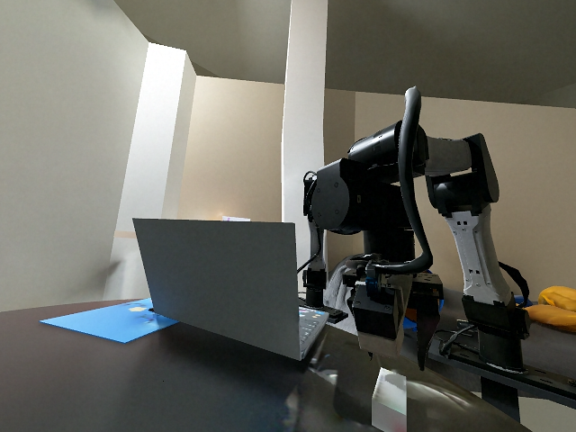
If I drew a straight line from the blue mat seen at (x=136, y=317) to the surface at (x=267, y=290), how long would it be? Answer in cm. 34.1cm.
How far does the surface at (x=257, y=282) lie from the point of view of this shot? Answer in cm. 28.8cm.
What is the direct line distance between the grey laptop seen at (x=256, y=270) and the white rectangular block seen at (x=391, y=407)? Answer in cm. 20.5cm.
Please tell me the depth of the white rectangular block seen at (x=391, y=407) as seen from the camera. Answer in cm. 19.4cm.
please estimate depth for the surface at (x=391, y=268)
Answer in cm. 15.7cm.
